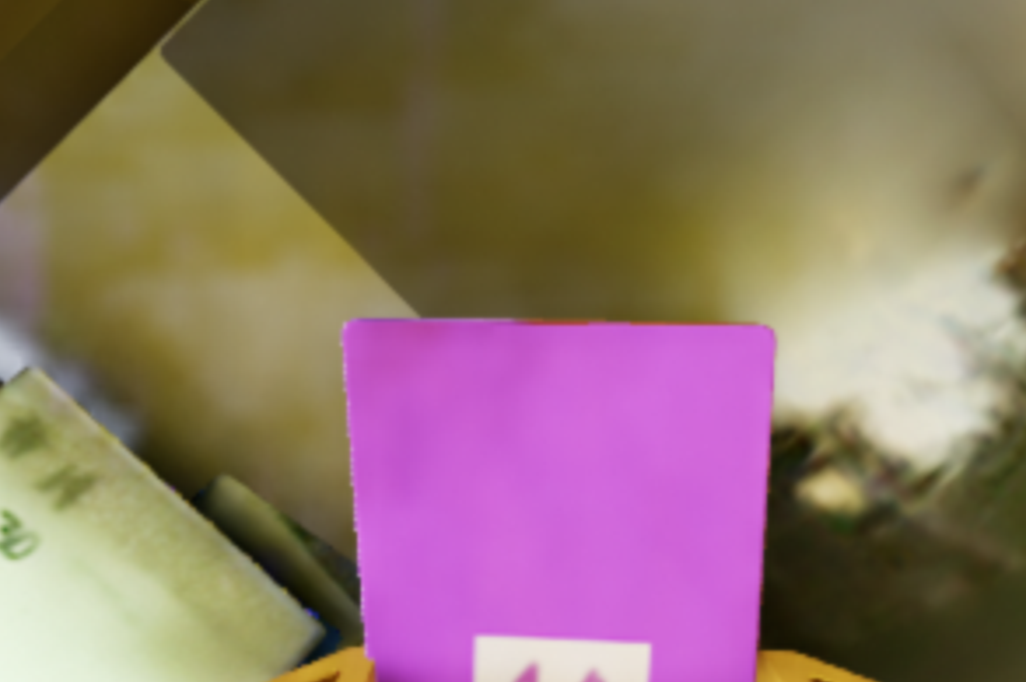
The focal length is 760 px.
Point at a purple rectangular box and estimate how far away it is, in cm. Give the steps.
Location: (530, 470)
Opposite edges: (361, 582), (759, 588)
Span in the image = √((759 − 361)² + (588 − 582)²) = 398 px
Actual span ≈ 5.1 cm
Depth = focal length × actual span / span in the image = 760 × 5.1 / 398 = 9.7 cm
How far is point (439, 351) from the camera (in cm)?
9.3
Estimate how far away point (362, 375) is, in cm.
9.3
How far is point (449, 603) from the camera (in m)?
0.098
